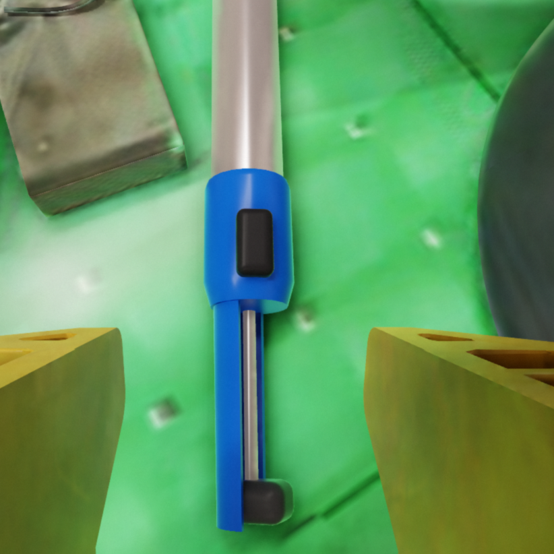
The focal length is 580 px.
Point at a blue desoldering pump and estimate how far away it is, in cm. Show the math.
Position in the image: (236, 230)
Edge pixels: (204, 215), (291, 212)
Apparent size = √((291 − 204)² + (215 − 212)²) = 87 px
True size ≈ 2.3 cm
Depth = focal length × true size ÷ apparent size = 580 × 2.3 ÷ 87 = 15.3 cm
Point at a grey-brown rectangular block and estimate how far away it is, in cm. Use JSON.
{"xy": [60, 63], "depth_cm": 16.6}
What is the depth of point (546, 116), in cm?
14.2
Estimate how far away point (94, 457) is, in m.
0.072
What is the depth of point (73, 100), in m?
0.162
